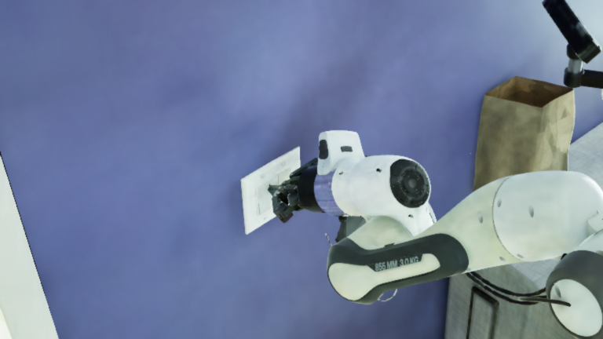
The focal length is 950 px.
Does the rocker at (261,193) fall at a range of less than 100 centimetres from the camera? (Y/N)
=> N
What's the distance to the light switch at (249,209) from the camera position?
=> 162 centimetres
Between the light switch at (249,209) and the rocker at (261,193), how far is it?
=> 4 centimetres
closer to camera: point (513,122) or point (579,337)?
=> Point (579,337)
